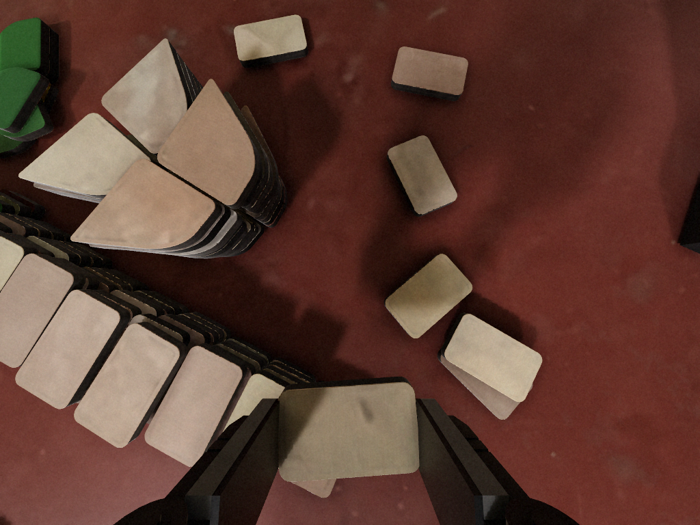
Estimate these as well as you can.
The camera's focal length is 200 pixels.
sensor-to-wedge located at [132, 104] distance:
3.8 inches
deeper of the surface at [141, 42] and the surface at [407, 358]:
the surface at [141, 42]
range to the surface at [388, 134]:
5.4 inches
